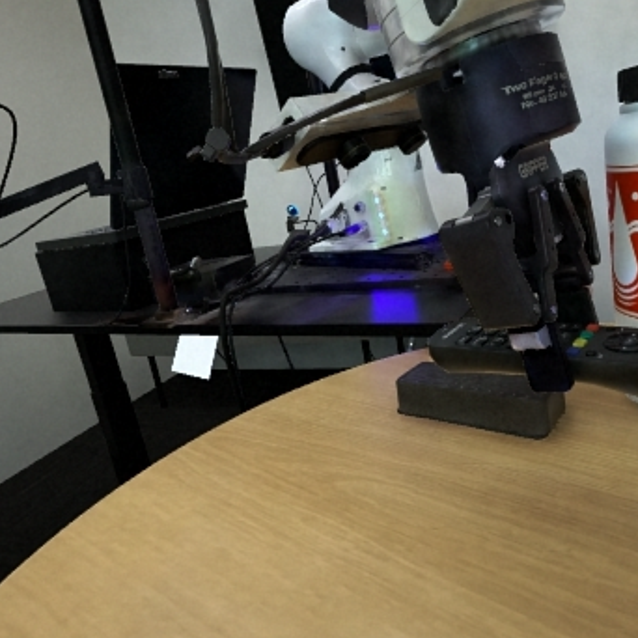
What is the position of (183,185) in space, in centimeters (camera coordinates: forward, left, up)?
(99.8, 24.5, 24.3)

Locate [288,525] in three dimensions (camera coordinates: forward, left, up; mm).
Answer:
(350, 19, -128)

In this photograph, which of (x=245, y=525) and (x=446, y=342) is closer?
(x=446, y=342)

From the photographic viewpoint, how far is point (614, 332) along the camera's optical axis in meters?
0.294

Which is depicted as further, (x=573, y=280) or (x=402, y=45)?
(x=573, y=280)

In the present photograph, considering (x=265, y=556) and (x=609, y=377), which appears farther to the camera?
(x=265, y=556)

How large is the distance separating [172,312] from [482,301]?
0.630m

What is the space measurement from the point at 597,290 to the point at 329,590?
190.0 cm

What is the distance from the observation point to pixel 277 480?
1.321 ft

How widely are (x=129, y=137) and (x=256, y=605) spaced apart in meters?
0.653

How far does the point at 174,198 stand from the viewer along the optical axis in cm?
99.2

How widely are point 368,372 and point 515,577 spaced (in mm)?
304

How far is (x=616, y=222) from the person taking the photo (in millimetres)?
377

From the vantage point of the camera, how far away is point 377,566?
0.301 m

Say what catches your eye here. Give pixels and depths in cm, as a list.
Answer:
- black remote control [599,362]: 26.7 cm
- robot desk [75,290]: 102.6 cm

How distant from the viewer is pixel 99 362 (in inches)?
57.69

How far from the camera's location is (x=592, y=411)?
40.7cm

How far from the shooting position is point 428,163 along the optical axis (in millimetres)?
2012
